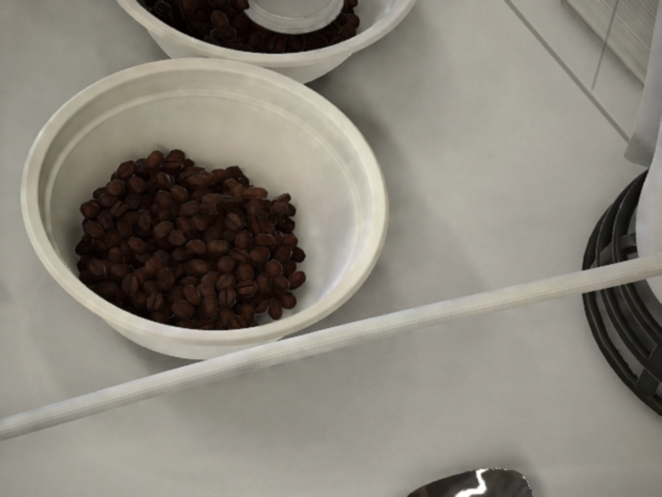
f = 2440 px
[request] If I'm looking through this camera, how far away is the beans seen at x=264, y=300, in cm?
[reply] 106.2cm.
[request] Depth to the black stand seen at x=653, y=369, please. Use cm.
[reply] 104.9cm.
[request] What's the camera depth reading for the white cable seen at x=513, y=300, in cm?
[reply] 93.9cm.
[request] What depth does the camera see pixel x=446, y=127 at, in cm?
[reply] 114.8cm.
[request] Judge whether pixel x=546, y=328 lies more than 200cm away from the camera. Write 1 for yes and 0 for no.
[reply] 0
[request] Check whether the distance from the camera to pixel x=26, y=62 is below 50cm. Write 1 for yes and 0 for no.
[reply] 0
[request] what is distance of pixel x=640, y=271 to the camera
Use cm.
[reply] 93.4cm.
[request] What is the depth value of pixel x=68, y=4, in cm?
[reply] 117.1cm.
